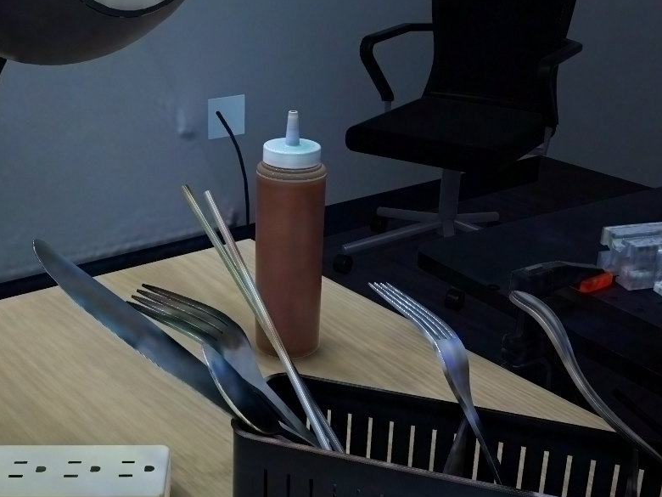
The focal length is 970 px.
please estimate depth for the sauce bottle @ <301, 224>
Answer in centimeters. 66 cm.
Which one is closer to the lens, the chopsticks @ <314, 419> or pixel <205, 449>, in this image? The chopsticks @ <314, 419>.
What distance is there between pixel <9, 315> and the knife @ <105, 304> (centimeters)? 39 cm.
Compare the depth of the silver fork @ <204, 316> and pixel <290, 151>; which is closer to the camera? The silver fork @ <204, 316>.
